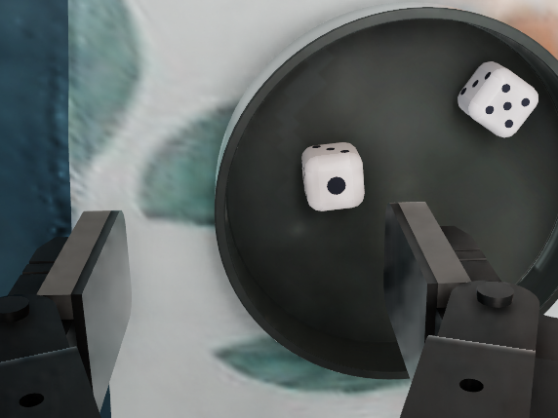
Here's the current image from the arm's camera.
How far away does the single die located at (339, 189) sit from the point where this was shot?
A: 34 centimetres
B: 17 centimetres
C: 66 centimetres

B

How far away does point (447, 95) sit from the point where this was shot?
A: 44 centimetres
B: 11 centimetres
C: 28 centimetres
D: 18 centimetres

D

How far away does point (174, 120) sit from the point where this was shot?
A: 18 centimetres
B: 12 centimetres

A

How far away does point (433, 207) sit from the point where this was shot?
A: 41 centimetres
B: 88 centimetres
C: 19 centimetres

C

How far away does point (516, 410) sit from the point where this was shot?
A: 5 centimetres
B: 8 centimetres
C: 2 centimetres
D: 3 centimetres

B

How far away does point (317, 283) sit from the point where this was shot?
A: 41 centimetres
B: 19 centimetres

B

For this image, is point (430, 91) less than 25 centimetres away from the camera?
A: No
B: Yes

B

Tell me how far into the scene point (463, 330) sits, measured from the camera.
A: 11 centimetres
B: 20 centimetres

A

